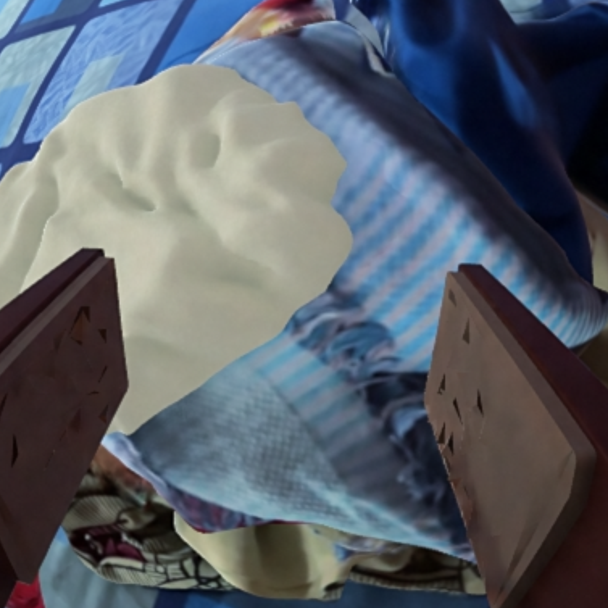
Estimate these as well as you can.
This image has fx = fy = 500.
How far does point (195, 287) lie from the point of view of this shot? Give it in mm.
165 millimeters.
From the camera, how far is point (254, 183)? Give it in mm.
165 millimeters.
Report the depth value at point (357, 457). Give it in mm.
197 millimeters.
